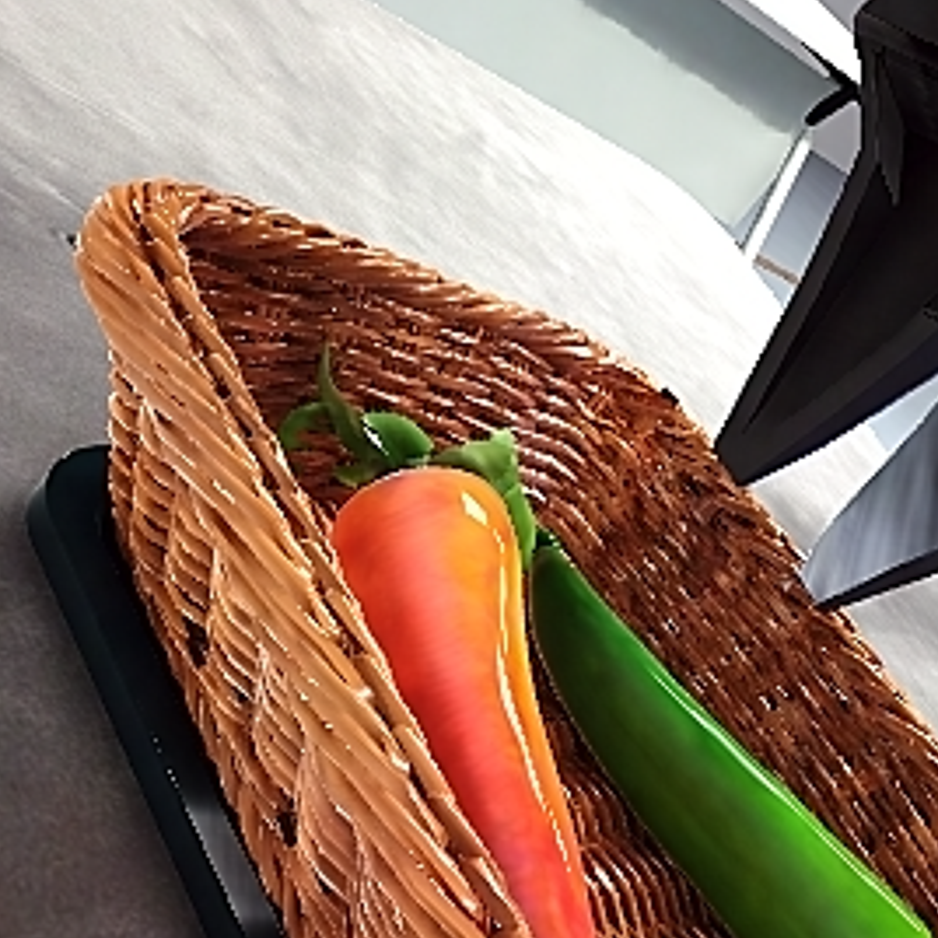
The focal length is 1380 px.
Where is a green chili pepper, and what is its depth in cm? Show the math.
Position in the image: (785, 904)
Opposite edges: (682, 872), (779, 780)
Apparent size = sqrt((779 - 682)^2 + (872 - 780)^2) = 134 px
Real size ≈ 2.9 cm
Depth = focal length * real size / apparent size = 1380 * 2.9 / 134 = 29.9 cm
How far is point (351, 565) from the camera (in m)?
0.28
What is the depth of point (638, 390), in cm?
39.0
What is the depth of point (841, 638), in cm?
35.0
